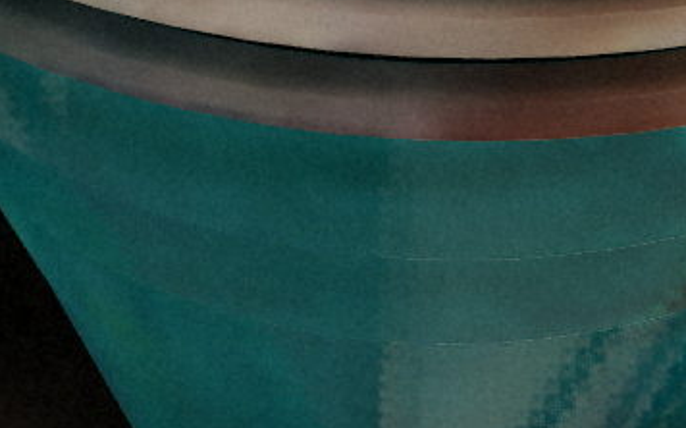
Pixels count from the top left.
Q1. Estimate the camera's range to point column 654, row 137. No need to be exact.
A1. 3 in

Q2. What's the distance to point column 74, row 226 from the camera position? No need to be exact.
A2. 4 in

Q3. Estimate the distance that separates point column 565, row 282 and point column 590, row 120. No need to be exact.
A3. 1 in

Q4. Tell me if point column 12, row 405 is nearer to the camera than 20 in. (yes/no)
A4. Yes

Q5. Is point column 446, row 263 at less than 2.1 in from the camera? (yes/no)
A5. No

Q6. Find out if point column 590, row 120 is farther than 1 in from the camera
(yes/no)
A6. Yes

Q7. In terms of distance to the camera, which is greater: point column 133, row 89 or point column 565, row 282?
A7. Point column 565, row 282

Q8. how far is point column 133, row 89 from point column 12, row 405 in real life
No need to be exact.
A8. 8 in

